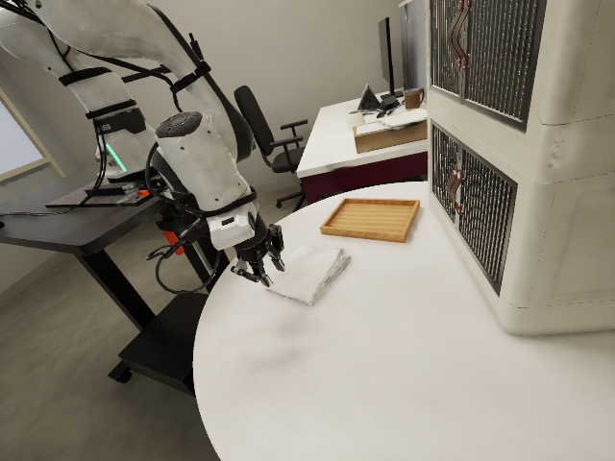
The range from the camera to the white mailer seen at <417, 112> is 1.290 m.
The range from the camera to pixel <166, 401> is 1.329 m.
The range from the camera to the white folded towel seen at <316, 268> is 0.672 m.
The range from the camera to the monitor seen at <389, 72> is 1.913 m.
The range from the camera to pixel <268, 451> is 0.395 m.
